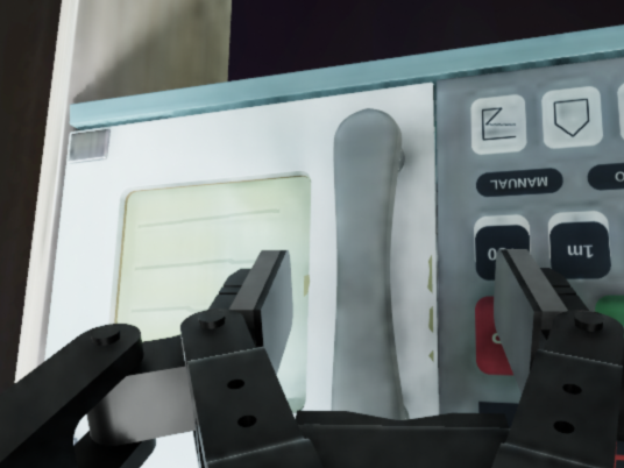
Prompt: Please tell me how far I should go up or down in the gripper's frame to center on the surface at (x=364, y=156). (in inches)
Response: Go 1.2 inches up.

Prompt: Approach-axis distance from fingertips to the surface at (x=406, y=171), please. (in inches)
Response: About 1.8 inches, forward only.

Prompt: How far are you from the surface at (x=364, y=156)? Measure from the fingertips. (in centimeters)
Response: Close to 3.8 centimeters.

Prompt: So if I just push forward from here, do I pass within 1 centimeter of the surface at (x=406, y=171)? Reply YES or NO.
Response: NO

